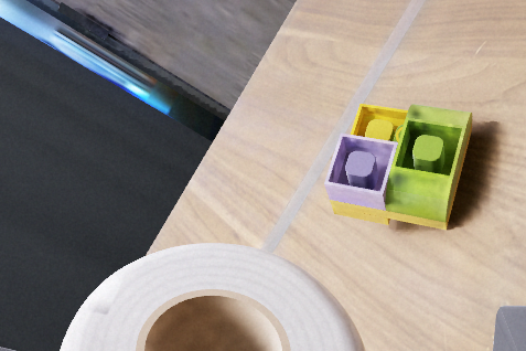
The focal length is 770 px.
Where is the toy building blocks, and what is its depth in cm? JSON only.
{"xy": [400, 150], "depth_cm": 41.3}
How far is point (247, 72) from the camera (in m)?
1.97
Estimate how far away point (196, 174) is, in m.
0.77
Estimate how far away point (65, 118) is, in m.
1.81
